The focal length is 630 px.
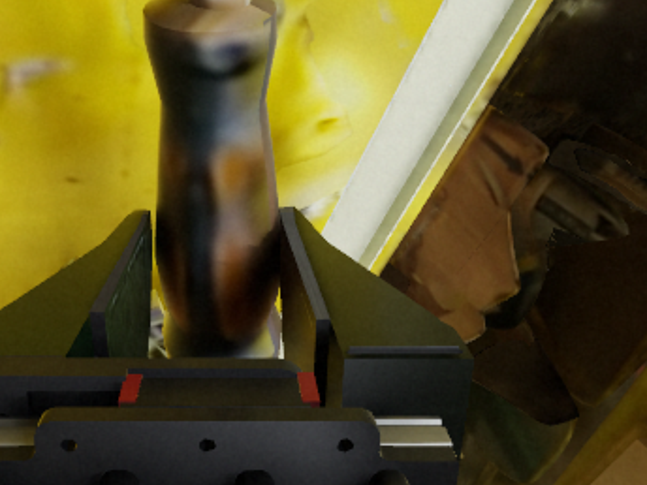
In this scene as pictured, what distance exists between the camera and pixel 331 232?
29.8 centimetres

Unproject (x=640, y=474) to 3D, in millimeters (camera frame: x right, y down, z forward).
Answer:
(369, 274, 832)

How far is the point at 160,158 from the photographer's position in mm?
154

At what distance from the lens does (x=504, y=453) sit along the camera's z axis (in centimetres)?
142.0

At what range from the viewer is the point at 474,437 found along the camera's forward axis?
4.902 feet

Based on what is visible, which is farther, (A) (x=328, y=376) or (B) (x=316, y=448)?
(A) (x=328, y=376)

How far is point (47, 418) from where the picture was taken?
87mm

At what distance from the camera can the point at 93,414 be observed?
0.09m

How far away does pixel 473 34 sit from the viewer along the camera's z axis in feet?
0.81

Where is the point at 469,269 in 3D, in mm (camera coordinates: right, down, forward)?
(198, 37, 920)

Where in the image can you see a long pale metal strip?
[365,205]

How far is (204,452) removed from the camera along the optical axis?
0.09 meters

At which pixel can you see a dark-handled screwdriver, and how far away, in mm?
(224,237), 159 mm

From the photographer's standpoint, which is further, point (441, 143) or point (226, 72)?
point (441, 143)

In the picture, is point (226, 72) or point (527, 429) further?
point (527, 429)

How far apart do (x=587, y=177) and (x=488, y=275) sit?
188 mm

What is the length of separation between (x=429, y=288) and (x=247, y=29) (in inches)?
35.45

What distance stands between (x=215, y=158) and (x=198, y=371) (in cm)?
6.1

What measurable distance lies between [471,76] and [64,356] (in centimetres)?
20.5
